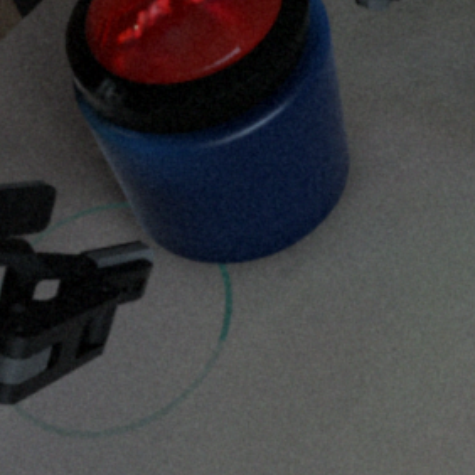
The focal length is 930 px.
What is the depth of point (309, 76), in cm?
35.6
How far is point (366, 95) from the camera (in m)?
0.454
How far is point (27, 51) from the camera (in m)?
0.536
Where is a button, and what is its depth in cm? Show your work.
Location: (260, 96)
Edge pixels: (102, 152), (331, 38)
Span in the image = sqrt((331 - 102)**2 + (152 - 38)**2) = 256 px
True span ~ 10.1 cm
Distance from the camera = focal length * true span / span in the image = 930 * 10.1 / 256 = 36.7 cm
